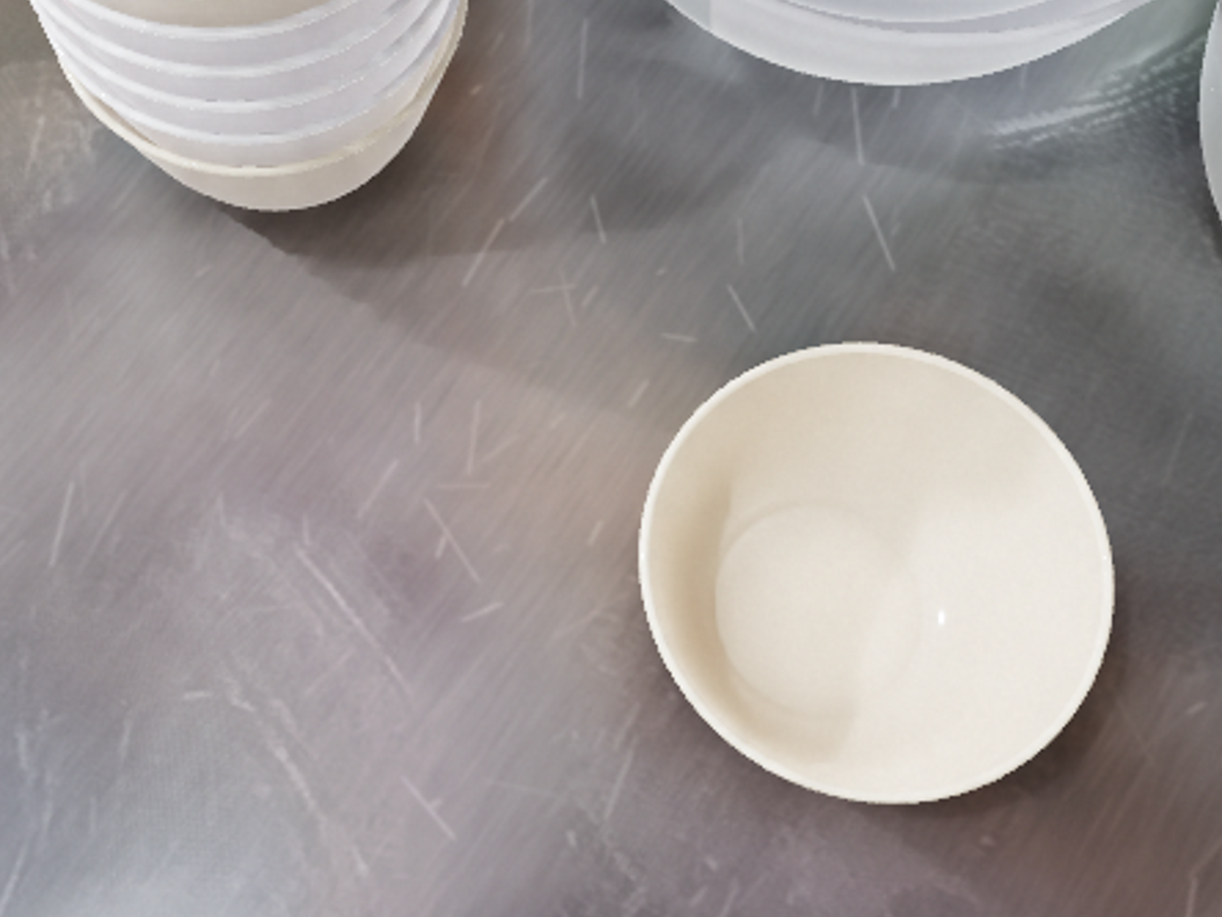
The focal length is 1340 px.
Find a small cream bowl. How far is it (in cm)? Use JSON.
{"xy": [794, 508], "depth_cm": 30.9}
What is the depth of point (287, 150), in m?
0.279
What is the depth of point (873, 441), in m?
0.297
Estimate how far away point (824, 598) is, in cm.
30.5
